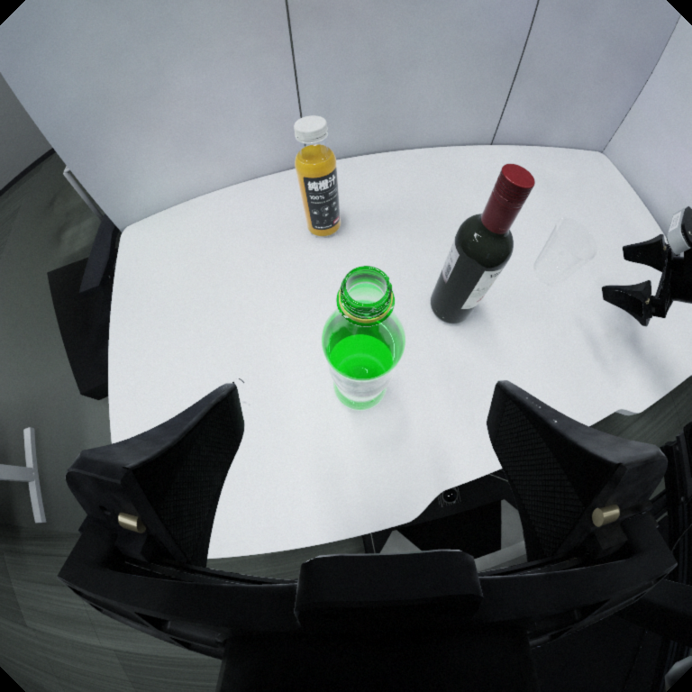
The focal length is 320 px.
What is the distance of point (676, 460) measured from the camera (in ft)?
1.02

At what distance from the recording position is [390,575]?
27 mm

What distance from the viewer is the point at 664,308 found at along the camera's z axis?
0.24m

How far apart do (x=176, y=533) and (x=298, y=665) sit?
59 millimetres

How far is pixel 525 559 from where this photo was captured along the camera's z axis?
25.47 inches

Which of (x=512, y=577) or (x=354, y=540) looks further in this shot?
(x=354, y=540)

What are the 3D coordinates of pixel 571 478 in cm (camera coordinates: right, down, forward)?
(5.7, 3.4, 6.3)

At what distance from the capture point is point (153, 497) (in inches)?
2.41

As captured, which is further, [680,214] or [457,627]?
[680,214]

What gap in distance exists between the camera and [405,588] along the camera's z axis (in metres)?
0.03

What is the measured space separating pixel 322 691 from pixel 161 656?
5.549 ft

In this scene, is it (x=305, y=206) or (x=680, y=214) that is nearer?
(x=680, y=214)

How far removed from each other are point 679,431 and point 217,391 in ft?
6.64

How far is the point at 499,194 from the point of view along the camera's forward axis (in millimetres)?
224

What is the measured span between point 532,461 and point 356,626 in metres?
0.08

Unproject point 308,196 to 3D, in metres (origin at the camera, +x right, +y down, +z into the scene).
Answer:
(-0.049, -0.197, 0.397)

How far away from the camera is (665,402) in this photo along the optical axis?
3.463 feet
